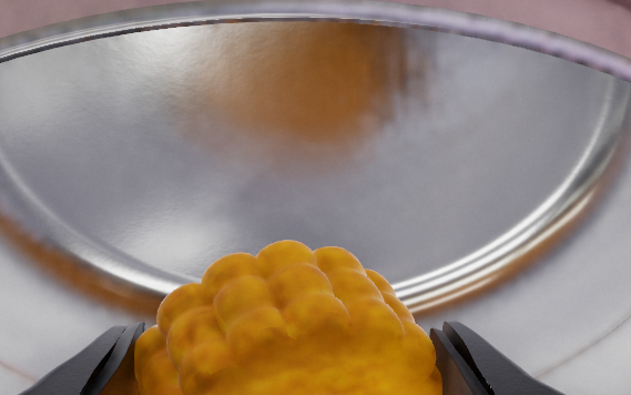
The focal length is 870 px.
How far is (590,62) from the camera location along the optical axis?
2.68 inches

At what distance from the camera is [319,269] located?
0.455 feet

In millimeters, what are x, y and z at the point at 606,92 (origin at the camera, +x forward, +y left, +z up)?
(150, -50, 18)

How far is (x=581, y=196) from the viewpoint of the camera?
167mm

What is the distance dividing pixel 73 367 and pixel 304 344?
3.2 centimetres

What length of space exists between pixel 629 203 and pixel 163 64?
0.09 meters

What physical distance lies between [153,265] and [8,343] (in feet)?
0.11

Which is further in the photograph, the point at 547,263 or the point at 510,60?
the point at 547,263

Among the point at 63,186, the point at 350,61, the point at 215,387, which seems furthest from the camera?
the point at 63,186

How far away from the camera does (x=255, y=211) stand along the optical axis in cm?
17.1

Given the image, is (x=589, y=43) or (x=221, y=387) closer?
(x=589, y=43)

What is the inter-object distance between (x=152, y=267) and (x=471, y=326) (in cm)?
6.9

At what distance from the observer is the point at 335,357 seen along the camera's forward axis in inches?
5.01

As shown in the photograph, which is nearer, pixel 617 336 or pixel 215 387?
pixel 215 387

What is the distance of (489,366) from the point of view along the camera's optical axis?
4.68 inches

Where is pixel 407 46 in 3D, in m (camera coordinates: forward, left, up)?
(0.141, -0.015, 0.025)

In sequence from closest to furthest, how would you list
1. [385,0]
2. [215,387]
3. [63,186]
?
[385,0]
[215,387]
[63,186]

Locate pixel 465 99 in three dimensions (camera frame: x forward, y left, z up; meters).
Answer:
(0.150, -0.026, 0.017)

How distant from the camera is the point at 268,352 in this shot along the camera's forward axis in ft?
0.40

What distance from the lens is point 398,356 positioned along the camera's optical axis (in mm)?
131

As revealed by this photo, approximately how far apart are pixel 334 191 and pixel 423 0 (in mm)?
102

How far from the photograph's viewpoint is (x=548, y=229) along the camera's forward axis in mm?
174
